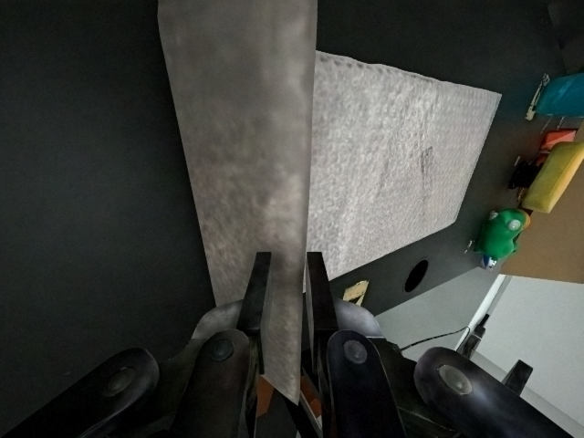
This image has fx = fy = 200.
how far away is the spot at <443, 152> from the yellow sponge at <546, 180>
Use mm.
371
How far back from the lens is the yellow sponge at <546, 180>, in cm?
42
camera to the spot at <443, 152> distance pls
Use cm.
27
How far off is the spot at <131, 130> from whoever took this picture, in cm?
10
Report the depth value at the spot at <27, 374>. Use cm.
12
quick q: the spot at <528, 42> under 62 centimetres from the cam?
yes
